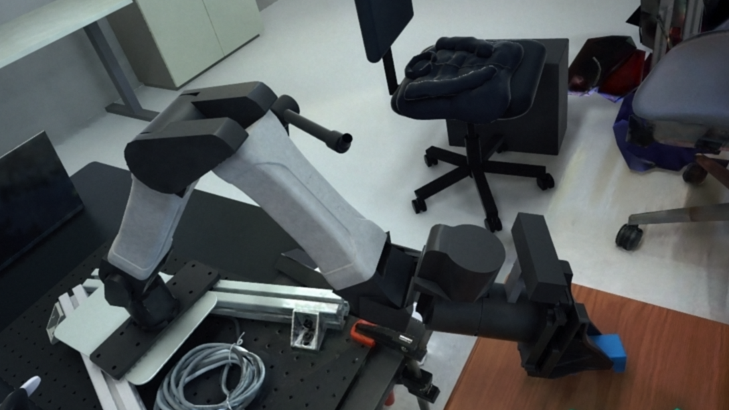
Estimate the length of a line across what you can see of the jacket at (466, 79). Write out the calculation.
Actual span ≈ 33.3 cm
Endpoints: (405, 75), (509, 83)
Span in the image = √((509 - 405)² + (83 - 75)²) = 104 px
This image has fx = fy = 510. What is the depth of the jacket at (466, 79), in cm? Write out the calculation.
Depth = focal length · actual span / span in the image = 510 · 33.3 / 104 = 163.3 cm
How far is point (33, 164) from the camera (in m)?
1.004
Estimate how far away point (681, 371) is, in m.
0.556
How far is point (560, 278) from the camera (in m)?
0.444
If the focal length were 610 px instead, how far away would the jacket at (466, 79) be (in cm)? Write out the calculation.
Depth = focal length · actual span / span in the image = 610 · 33.3 / 104 = 195.3 cm
